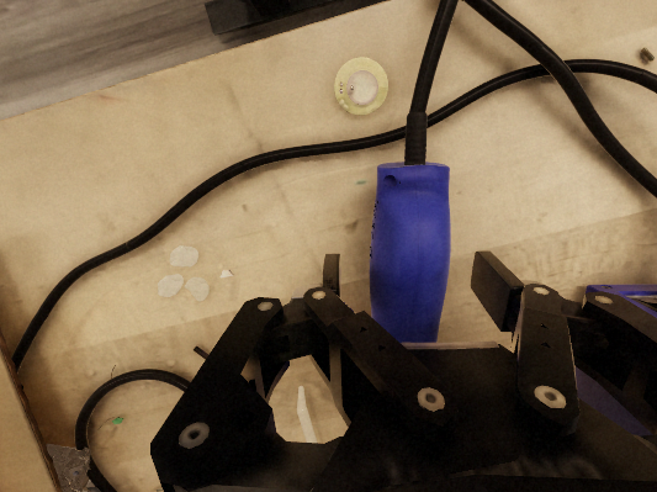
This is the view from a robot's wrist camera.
Input: In the wrist-mounted camera's frame, is an up or a down shift needed to point at the piezo disc @ [361, 91]? Use a full sentence.
Output: In the gripper's camera frame, the direction toward the piezo disc @ [361, 91] is up.
Input: In the wrist-mounted camera's frame, is an up or a down shift needed to point at the black cable @ [592, 123]? Use a full sentence.
Output: In the gripper's camera frame, the direction toward the black cable @ [592, 123] is up.
Input: In the wrist-mounted camera's frame, is an up or a down shift needed to point at pixel [449, 295]? Use a full sentence.
Output: In the gripper's camera frame, the direction toward pixel [449, 295] is down.
Input: In the wrist-mounted camera's frame, is an up or a down shift needed to point at pixel [469, 89]? Use a full sentence.
Output: In the gripper's camera frame, the direction toward pixel [469, 89] is up.
